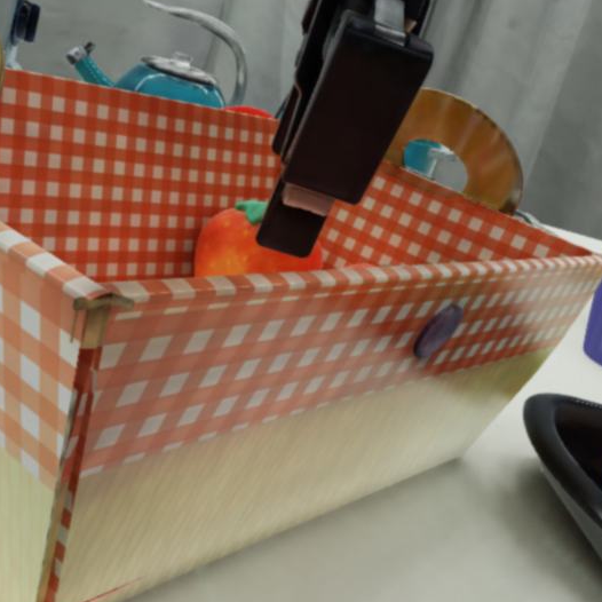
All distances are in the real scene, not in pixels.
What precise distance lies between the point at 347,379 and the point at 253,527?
5.7 cm

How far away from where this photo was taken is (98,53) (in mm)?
1356

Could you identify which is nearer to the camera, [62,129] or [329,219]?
[62,129]

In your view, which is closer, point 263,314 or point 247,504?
point 263,314

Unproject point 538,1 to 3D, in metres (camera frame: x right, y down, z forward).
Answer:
(0.433, -0.545, 1.524)

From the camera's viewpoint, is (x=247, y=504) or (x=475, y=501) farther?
(x=475, y=501)

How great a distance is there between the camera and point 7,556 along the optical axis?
173 mm

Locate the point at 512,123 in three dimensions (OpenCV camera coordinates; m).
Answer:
(0.407, -0.343, 1.610)

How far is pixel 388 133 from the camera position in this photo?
0.818 feet

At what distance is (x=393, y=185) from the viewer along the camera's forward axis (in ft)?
1.272

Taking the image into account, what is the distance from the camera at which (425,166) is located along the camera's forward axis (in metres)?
0.740

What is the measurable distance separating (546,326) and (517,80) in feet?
4.493

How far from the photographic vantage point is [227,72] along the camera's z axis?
141.4 centimetres

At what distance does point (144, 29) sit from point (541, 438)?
1.204 metres

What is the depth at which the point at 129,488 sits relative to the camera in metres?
0.177

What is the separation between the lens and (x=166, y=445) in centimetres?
17.6

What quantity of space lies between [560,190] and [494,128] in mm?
1355
